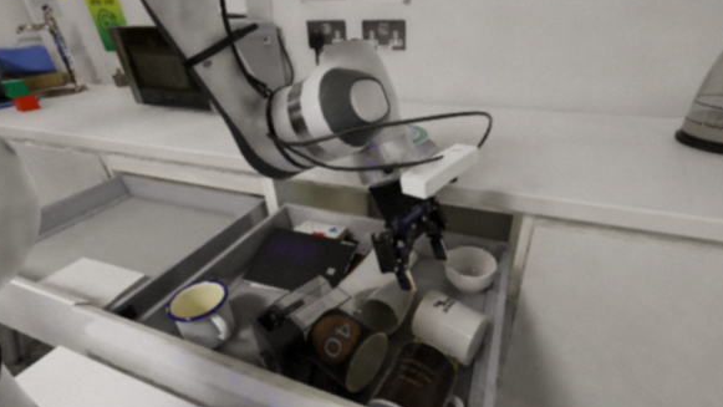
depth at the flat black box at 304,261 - 0.739 m
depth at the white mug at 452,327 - 0.502 m
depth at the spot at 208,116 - 1.158 m
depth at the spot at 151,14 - 0.355 m
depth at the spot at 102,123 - 1.140 m
